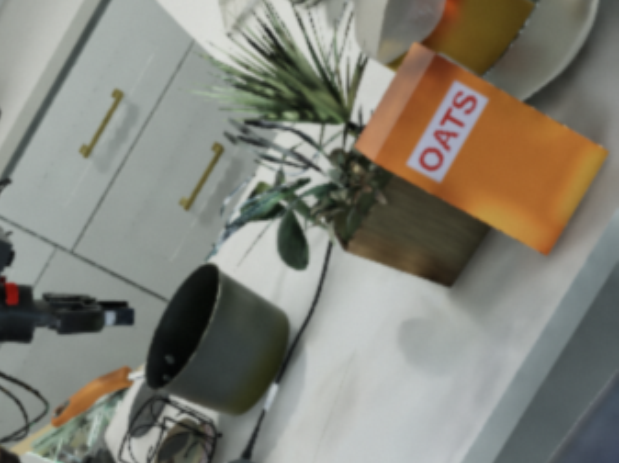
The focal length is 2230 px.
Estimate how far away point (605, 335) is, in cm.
237.5
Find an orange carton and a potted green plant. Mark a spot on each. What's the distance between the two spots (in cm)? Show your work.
Orange carton: pixel (454, 155), depth ≈ 215.9 cm
Potted green plant: pixel (388, 208), depth ≈ 230.3 cm
Gap in the image plane ≈ 6.9 cm
Depth gap = 230.3 - 215.9 = 14.4 cm
Distance = sqrt(gap in the image plane^2 + depth gap^2) = sqrt(6.9^2 + 14.4^2) = 16.0 cm
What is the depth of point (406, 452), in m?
2.288
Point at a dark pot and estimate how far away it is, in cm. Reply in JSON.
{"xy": [215, 318], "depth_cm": 262.8}
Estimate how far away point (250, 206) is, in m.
2.449
